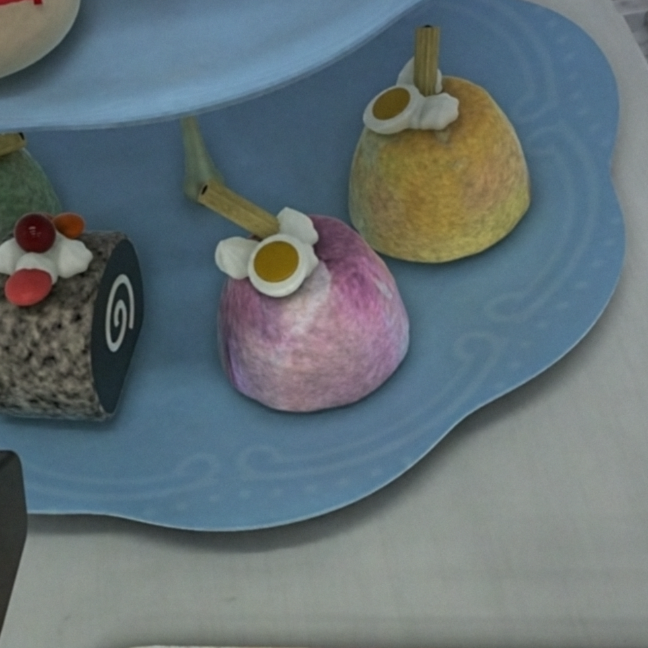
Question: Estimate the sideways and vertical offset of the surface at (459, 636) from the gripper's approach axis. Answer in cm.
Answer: Right 3.1 cm / down 9.5 cm

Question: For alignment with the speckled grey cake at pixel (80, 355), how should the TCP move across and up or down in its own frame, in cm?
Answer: Left 6.4 cm / down 3.5 cm

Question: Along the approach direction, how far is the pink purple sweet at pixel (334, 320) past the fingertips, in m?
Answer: 0.148 m

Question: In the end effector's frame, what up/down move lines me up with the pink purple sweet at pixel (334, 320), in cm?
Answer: Down 2.8 cm

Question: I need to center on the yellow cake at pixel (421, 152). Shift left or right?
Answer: Right

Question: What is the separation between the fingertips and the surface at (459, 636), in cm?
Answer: 14.6 cm

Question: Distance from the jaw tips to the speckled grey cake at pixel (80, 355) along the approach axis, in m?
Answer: 0.139 m

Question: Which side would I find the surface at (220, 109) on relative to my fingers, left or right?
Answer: Left

